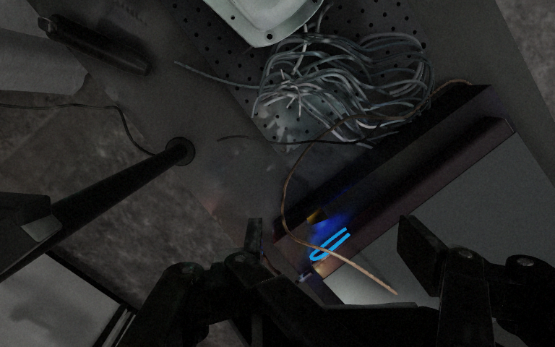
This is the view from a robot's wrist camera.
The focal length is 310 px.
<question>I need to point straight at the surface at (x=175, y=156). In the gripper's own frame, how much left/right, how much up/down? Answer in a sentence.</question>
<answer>To center the surface at (x=175, y=156) on the tool axis, the gripper moves 17.4 cm left and 3.3 cm down.</answer>
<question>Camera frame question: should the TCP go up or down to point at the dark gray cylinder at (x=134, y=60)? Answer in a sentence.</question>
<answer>In my own camera frame, to point at the dark gray cylinder I have to go up.</answer>
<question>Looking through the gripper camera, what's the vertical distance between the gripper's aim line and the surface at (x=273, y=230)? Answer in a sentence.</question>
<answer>Relative to where the jaws point in the wrist view, the surface at (x=273, y=230) is 17.3 cm down.</answer>
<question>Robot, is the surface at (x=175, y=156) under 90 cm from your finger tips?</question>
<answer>yes</answer>
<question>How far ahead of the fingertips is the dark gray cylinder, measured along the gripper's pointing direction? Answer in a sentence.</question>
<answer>Only counting the approach direction, the dark gray cylinder is forward of the fingertip plane by 35.8 cm.</answer>
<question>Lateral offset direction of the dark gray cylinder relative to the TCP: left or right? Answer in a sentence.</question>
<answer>Relative to the end effector, the dark gray cylinder falls on the left.</answer>
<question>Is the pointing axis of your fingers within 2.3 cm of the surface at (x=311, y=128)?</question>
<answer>no</answer>
